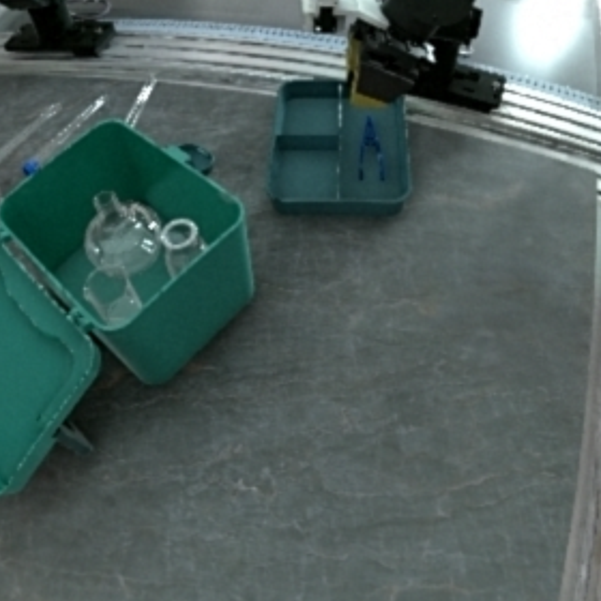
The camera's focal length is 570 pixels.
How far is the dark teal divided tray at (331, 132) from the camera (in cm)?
65.3
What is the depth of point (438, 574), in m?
0.46
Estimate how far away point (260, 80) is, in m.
0.71
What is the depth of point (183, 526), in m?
0.46
